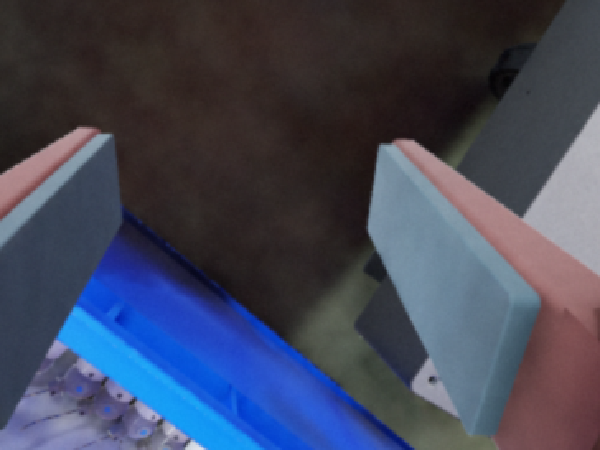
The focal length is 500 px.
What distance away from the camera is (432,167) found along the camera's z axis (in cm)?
8.8

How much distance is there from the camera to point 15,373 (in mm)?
56

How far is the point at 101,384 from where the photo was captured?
49.6cm

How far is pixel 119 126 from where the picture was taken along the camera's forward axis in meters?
0.797

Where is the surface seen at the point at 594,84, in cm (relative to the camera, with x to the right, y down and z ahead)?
(28.8, -13.6, 52.3)

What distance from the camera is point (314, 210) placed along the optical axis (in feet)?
2.861

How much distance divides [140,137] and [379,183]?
0.765 meters

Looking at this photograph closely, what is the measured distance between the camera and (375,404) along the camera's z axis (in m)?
0.938

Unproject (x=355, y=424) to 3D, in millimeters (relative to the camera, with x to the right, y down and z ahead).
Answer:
(58, 214, 527)

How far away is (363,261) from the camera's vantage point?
90.0 cm

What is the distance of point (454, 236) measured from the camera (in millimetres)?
66

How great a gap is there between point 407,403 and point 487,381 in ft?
3.178

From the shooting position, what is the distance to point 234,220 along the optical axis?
0.848 meters

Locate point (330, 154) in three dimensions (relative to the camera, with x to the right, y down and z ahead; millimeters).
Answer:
(50, -118, 866)

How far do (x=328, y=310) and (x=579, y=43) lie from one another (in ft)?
1.759

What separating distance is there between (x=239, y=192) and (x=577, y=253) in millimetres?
508

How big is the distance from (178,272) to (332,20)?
0.536 m

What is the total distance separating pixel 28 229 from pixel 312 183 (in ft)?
2.662
